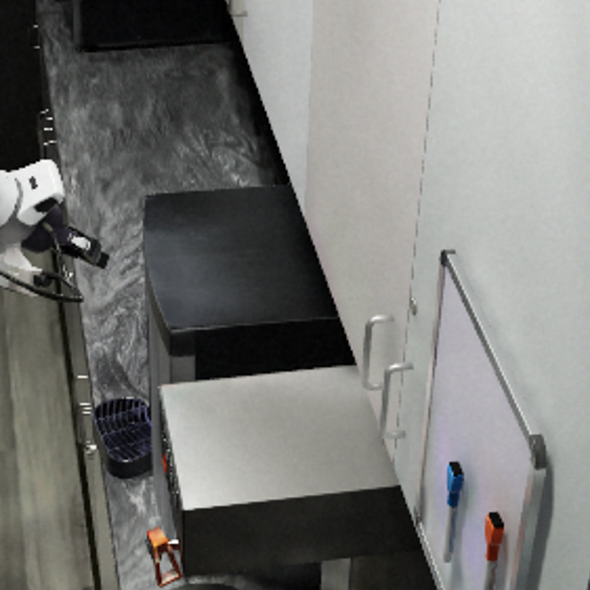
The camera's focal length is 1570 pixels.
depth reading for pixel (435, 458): 1.55m
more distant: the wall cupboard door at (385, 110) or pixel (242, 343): pixel (242, 343)
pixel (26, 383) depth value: 3.76m
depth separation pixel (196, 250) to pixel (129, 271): 0.64m
